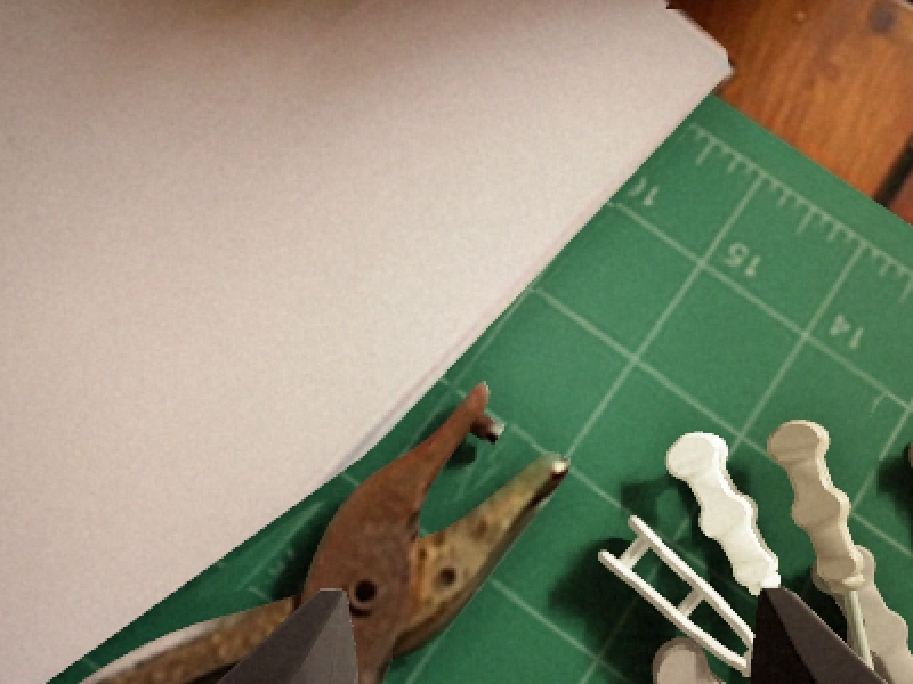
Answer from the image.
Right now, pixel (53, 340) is 12 centimetres from the gripper tips.
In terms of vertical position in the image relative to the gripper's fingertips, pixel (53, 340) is further up.
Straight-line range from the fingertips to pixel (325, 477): 8 centimetres.
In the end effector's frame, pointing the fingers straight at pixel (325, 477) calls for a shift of 4 centimetres to the left and 3 centimetres down.
